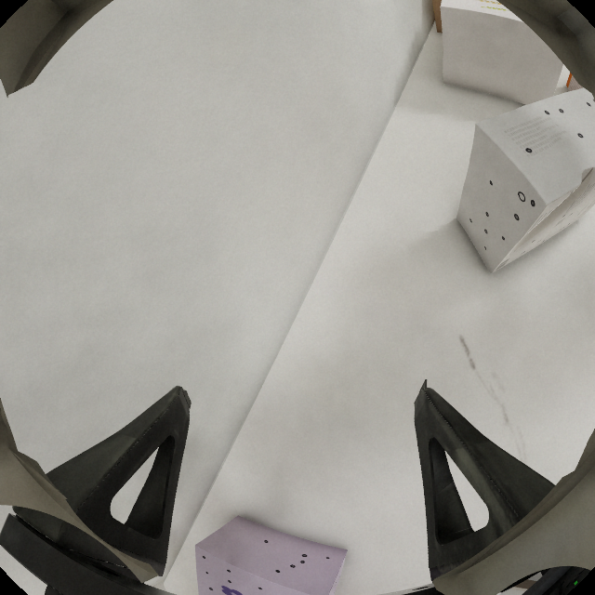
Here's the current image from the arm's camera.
From the camera, how far is the white box at 531,146 in cm? No need to be exact. Leave out the unit. Answer: 11
How far into the scene is pixel 116,134, counting from the camera in cm? No need to be exact. Leave out the unit. Answer: 9
Depth comparison between pixel 279,226 and pixel 529,202: which is farther? Answer: pixel 279,226
What's the camera depth reading for pixel 368,42 in cm? No need to be exact. Leave out the unit. Answer: 19
